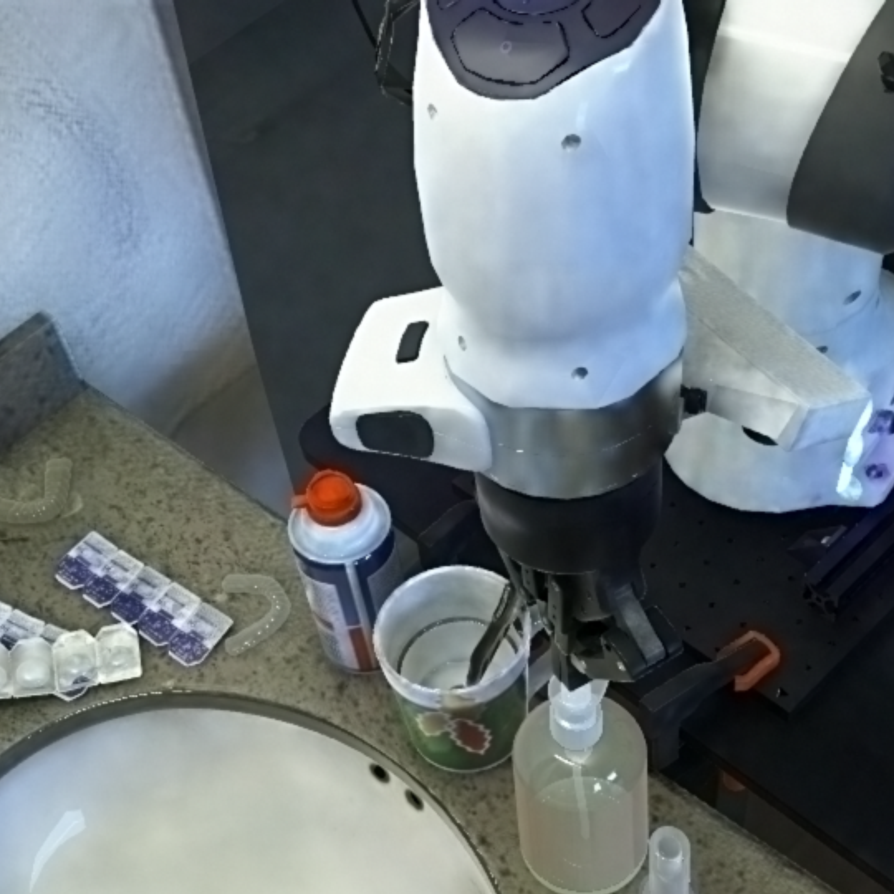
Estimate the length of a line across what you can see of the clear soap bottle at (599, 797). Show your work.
True size ≈ 7.1 cm
Opposite edges: (516, 800), (647, 796)
Size in pixels = √((647 - 516)² + (800 - 796)²) = 131 px
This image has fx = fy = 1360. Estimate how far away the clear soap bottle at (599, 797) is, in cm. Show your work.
Depth = focal length × true size / size in pixels = 1360 × 7.1 / 131 = 73.7 cm
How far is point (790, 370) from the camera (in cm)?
51.9
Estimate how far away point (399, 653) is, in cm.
84.0
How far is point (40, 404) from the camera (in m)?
1.08
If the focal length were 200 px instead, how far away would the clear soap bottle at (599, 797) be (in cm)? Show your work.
Depth = focal length × true size / size in pixels = 200 × 7.1 / 131 = 10.8 cm
